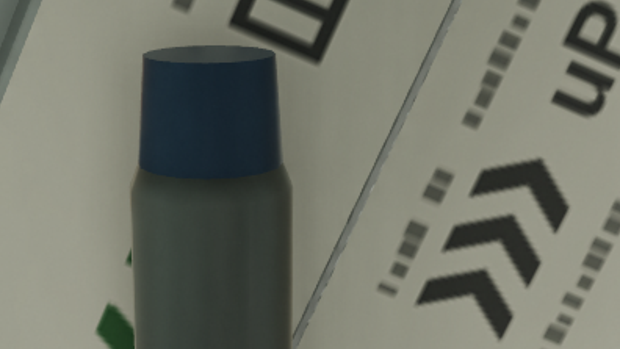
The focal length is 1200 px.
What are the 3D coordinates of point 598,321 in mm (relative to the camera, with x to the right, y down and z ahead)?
(31, 16, 131)

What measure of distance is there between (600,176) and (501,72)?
1.5cm

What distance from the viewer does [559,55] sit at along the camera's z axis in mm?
124

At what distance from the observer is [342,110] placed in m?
0.124

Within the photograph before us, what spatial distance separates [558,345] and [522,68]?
0.030 metres

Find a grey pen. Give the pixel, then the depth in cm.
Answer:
[226, 345], 9.6 cm

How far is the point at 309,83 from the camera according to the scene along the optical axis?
0.404 feet

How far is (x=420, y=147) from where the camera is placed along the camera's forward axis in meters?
0.125

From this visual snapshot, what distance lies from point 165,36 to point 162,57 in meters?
0.027

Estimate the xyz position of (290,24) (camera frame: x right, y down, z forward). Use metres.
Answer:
(-0.002, -0.015, 0.122)

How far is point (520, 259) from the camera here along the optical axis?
0.129 m

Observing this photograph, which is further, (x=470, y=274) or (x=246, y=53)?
(x=470, y=274)

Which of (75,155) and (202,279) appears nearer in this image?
(202,279)

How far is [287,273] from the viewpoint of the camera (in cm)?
9.9

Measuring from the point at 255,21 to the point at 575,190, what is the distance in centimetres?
3.8

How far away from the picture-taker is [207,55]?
3.77 inches

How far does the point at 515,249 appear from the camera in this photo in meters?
0.128
